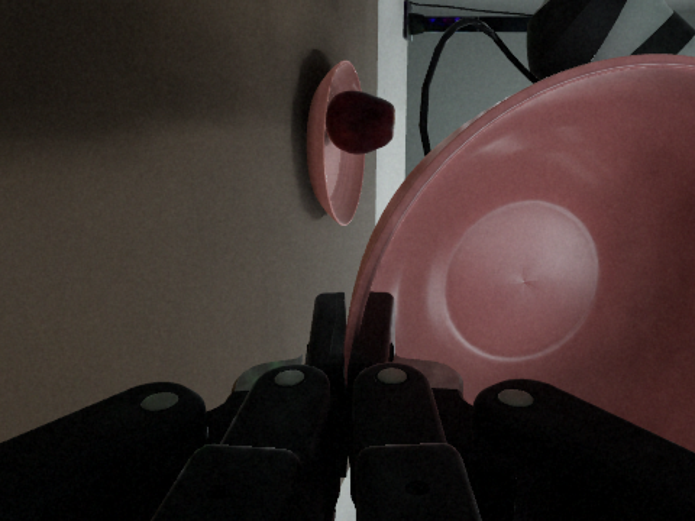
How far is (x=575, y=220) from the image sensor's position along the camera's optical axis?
0.548ft

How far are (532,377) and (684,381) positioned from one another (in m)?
0.042

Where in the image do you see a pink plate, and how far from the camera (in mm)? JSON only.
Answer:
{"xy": [330, 174], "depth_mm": 782}

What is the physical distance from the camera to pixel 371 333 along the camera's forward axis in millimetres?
111

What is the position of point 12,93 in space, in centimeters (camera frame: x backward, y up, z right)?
(-29.6, 7.8, -15.5)

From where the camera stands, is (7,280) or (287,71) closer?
(7,280)

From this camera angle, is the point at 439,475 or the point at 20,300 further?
the point at 20,300

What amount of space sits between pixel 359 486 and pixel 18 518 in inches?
1.58

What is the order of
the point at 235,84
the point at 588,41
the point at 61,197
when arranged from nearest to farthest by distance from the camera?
the point at 61,197
the point at 588,41
the point at 235,84

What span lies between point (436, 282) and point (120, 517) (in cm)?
9.7

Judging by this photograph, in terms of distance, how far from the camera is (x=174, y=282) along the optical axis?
0.442m

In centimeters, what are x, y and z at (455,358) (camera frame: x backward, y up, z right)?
(-17.1, -2.8, 3.1)

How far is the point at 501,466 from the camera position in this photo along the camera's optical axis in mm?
80

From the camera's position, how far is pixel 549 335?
17.6 centimetres

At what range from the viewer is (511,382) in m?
0.089

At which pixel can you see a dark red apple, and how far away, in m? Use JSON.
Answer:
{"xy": [368, 113], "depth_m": 0.710}

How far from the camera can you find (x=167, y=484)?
83mm

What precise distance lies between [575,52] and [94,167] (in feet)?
1.066

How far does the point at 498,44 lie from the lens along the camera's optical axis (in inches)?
18.40
